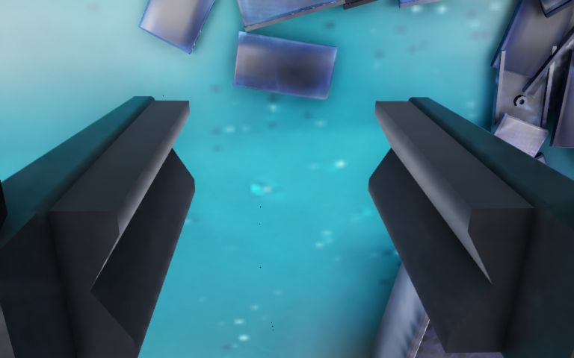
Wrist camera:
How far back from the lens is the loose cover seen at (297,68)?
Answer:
5.2 inches.
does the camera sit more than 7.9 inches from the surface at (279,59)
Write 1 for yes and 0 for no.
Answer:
0
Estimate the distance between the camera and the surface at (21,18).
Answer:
5.1 inches.
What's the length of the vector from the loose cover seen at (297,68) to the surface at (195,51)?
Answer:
1.1 inches.
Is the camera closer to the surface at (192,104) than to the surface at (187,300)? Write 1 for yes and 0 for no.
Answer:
1
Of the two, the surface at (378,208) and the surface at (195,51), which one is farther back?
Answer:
The surface at (195,51).
